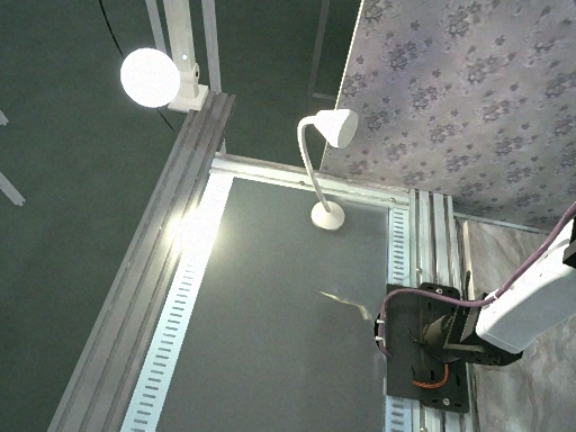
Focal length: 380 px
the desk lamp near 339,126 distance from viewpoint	20.4 inches
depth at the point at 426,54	21.2 inches
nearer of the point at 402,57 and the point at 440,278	the point at 402,57
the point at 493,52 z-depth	20.5 inches
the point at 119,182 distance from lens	65.5 inches
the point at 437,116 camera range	24.7 inches
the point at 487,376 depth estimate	23.6 inches
